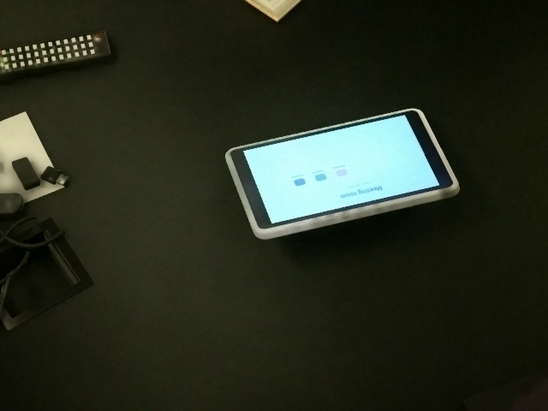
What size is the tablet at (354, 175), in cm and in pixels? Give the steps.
Real size ~ 26.4 cm
Endpoints: (241, 201), (444, 155)
Size in pixels = sqrt((444 - 241)**2 + (201 - 155)**2) = 208 px
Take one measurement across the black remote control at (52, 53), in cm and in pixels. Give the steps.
Real size ~ 4.4 cm
Endpoints: (50, 40), (56, 71)
Size in pixels = sqrt((56 - 50)**2 + (71 - 40)**2) = 32 px
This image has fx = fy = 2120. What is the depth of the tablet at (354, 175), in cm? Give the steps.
Depth = focal length * real size / size in pixels = 2120 * 26.4 / 208 = 269.1 cm
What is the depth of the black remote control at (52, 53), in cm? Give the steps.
Depth = focal length * real size / size in pixels = 2120 * 4.4 / 32 = 291.5 cm
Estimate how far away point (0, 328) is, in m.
2.612
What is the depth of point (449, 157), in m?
2.744
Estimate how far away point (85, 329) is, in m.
2.609
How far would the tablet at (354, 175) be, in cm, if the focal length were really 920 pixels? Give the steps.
Depth = focal length * real size / size in pixels = 920 * 26.4 / 208 = 116.8 cm
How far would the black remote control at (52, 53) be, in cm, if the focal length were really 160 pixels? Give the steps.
Depth = focal length * real size / size in pixels = 160 * 4.4 / 32 = 22.0 cm
